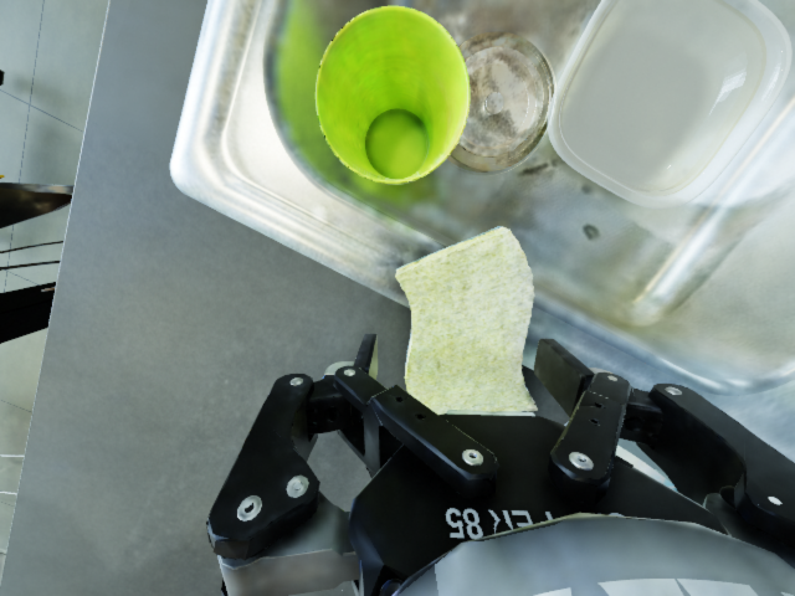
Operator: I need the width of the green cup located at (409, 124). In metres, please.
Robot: 0.087
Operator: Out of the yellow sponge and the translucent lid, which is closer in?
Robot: yellow sponge
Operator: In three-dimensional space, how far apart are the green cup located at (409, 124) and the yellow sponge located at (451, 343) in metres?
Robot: 0.208
